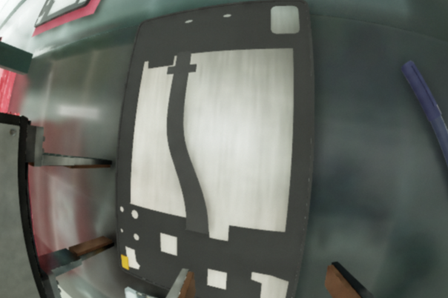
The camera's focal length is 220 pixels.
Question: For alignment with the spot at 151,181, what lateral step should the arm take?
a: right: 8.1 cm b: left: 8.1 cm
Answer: b: left: 8.1 cm

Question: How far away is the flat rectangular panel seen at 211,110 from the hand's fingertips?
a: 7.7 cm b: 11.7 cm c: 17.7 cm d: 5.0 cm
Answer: b: 11.7 cm

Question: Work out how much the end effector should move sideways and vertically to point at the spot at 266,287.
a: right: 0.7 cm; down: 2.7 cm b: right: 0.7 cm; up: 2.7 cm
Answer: a: right: 0.7 cm; down: 2.7 cm

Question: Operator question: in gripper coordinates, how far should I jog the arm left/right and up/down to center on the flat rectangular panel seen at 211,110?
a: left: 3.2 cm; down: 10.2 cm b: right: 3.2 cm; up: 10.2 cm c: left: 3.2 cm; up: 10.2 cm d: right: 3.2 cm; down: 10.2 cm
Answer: c: left: 3.2 cm; up: 10.2 cm

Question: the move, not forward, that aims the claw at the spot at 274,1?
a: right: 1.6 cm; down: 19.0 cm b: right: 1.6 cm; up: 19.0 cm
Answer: b: right: 1.6 cm; up: 19.0 cm

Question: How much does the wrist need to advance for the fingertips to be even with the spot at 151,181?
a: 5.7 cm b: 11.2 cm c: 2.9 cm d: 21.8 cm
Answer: a: 5.7 cm

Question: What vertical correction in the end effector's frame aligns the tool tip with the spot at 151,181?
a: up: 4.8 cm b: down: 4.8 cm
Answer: a: up: 4.8 cm

